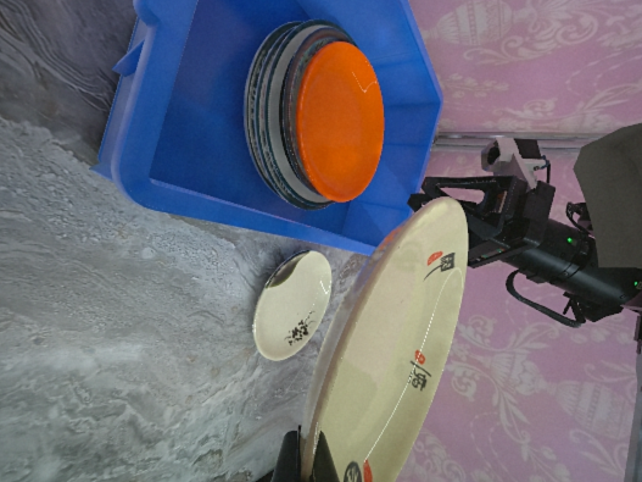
[request] Roughly how far is the orange plate @ 351,156 from the cream plate @ 425,270 in the actual scene?
A) 0.109 m
B) 0.340 m
C) 0.600 m
D) 0.193 m
[reply] D
[request] which of the orange plate @ 351,156 and the cream plate @ 425,270 does the camera see from farther away
A) the orange plate
B) the cream plate
[reply] A
[request] For the point at 355,67 and the point at 284,449, which is farther from the camera?
A) the point at 355,67
B) the point at 284,449
[reply] A
[request] From the camera's point of view, is the point at 40,459 or the point at 504,267 farther away?
A) the point at 504,267
B) the point at 40,459
[reply] A
[request] Determine the additional camera distance of the point at 355,243 over the point at 346,394.
A) 0.167 m
B) 0.031 m
C) 0.054 m
D) 0.095 m
[reply] A
[request] How far away from the viewer does the point at 400,25 sit?
A) 0.026 m
B) 0.270 m
C) 0.056 m
D) 0.123 m
[reply] B
